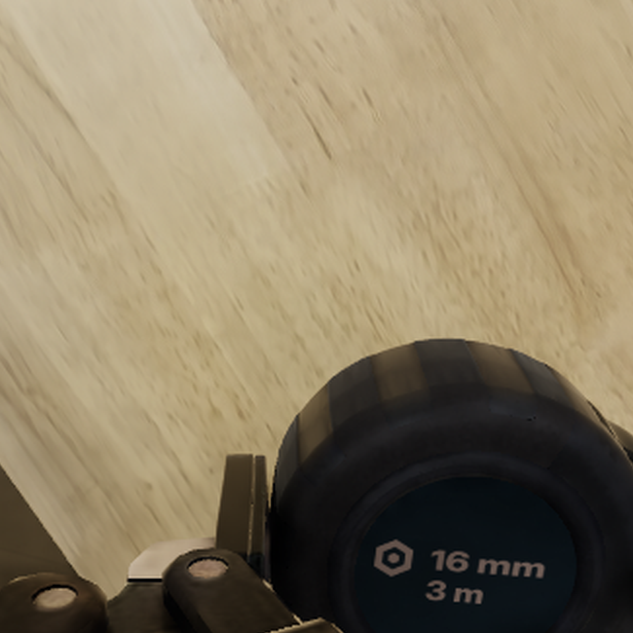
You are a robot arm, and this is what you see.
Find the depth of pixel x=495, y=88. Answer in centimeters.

28.5 cm.

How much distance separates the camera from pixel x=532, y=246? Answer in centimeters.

29.6 cm.

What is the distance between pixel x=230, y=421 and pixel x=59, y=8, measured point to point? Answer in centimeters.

14.1 cm.

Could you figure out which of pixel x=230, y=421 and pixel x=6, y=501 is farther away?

Pixel x=6, y=501.

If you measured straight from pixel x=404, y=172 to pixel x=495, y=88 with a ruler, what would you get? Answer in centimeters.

3.7 cm.

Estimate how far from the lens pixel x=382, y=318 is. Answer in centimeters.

30.1 cm.

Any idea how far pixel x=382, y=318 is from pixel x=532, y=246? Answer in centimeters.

5.2 cm.

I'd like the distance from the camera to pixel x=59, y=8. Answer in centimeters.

28.0 cm.

